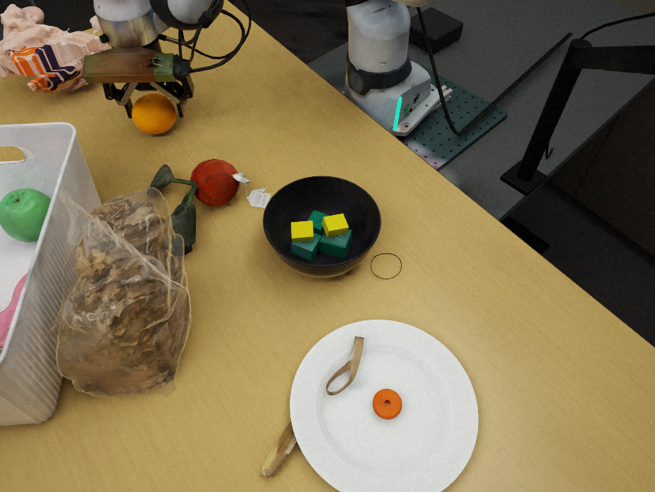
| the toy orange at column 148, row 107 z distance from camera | 91.9 centimetres. |
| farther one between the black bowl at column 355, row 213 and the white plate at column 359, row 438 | The black bowl. |
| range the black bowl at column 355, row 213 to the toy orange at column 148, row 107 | 42.1 centimetres. |
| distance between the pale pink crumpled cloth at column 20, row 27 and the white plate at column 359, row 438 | 93.9 centimetres. |
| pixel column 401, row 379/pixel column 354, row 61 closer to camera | Pixel column 401, row 379. |
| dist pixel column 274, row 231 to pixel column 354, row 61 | 38.9 centimetres. |
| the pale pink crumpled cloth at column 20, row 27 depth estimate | 96.3 centimetres. |
